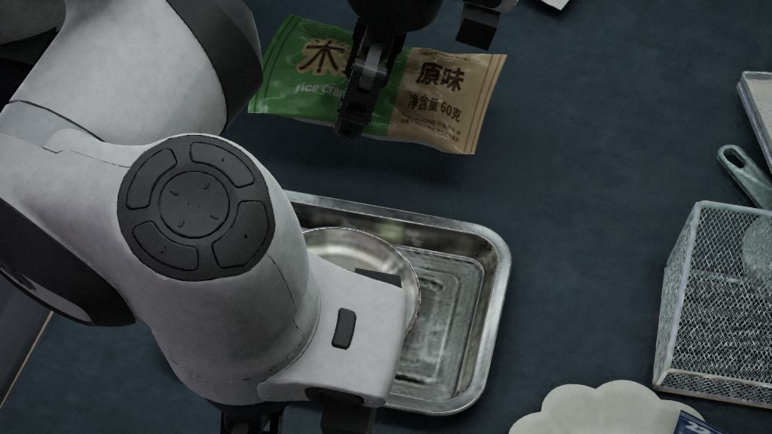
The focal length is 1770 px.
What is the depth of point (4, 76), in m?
1.546
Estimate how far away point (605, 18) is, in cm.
155.5
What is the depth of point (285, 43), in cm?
142.6
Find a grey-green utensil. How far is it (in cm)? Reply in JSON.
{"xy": [746, 181], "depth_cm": 142.0}
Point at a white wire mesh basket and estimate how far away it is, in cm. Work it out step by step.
Location: (672, 291)
Endpoints: (711, 399), (732, 205)
Size in the image = sqrt((732 - 711)**2 + (399 - 205)**2) = 195 px
True size ~ 14.5 cm
Distance from the camera = focal length * true size / size in the image = 1770 * 14.5 / 195 = 131.6 cm
